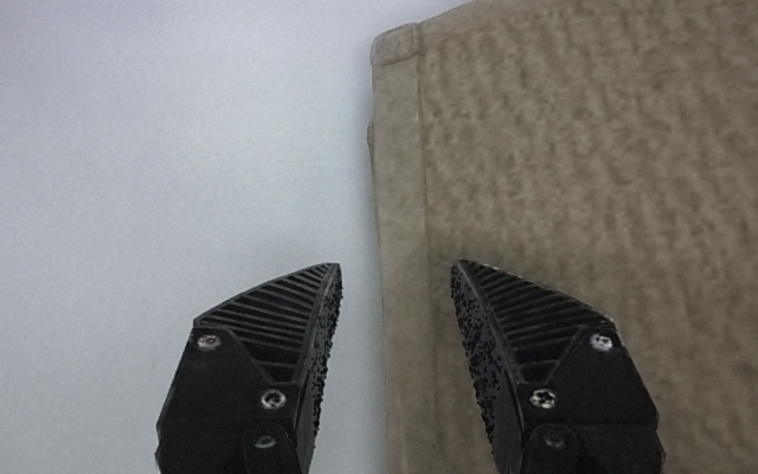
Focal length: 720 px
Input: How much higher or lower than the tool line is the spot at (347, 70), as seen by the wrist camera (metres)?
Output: 0.037 up
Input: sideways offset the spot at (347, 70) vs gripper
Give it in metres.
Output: 0.017 to the left
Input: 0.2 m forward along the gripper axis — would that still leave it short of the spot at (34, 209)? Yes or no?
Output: No
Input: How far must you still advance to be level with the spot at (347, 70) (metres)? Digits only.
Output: 0.092
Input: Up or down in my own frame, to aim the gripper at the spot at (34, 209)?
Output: down
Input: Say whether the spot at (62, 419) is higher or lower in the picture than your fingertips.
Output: Lower
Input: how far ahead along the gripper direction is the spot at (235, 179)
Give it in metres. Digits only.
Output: 0.077
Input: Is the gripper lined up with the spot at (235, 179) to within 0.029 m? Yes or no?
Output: No
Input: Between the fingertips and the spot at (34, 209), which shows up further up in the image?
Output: The spot at (34, 209)
